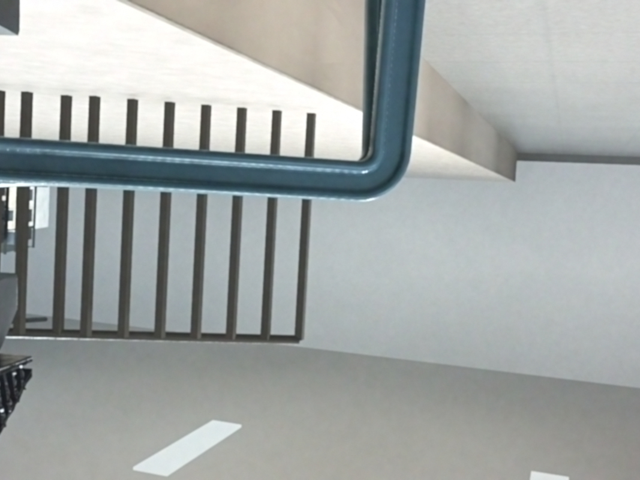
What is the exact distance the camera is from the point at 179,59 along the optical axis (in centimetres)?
174.3

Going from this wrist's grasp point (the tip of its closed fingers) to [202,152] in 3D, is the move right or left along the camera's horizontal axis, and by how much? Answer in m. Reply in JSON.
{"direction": "right", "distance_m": 0.042}

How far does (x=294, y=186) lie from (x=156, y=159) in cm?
3.9

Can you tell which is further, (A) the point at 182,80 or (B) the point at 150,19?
(A) the point at 182,80

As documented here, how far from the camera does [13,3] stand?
0.17 metres

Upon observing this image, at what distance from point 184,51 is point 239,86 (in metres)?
0.51

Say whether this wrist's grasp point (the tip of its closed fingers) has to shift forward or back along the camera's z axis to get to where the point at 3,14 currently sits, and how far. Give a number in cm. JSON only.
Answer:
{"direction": "back", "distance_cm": 2.1}

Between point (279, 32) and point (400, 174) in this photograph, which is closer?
point (400, 174)

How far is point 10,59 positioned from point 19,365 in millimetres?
1892

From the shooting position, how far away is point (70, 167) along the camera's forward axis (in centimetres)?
20.7

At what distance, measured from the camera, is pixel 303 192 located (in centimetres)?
22.0

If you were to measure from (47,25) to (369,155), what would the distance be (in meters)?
1.37

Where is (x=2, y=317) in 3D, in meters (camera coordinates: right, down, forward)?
(-0.073, 0.018, 0.176)

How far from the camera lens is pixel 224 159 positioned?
8.41 inches

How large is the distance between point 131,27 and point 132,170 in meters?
1.29

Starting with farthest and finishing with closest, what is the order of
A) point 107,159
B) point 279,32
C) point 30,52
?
point 279,32
point 30,52
point 107,159

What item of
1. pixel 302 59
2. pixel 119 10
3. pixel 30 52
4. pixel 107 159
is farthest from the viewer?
pixel 302 59

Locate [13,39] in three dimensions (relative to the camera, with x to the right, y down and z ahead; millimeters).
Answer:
(-635, -416, 1596)

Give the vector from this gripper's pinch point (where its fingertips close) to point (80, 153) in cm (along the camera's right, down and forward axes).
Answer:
(1.1, -0.2, 1.6)

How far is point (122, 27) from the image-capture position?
141.7 centimetres

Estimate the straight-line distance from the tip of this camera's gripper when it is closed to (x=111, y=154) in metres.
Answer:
0.03

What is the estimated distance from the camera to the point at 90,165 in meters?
0.21

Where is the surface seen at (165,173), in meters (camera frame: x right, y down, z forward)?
(-0.043, -0.018, 0.213)

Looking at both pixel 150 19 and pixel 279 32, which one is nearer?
pixel 150 19

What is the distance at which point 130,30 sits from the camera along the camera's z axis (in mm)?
1441

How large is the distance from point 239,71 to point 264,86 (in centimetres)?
24.4

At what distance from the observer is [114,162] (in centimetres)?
20.9
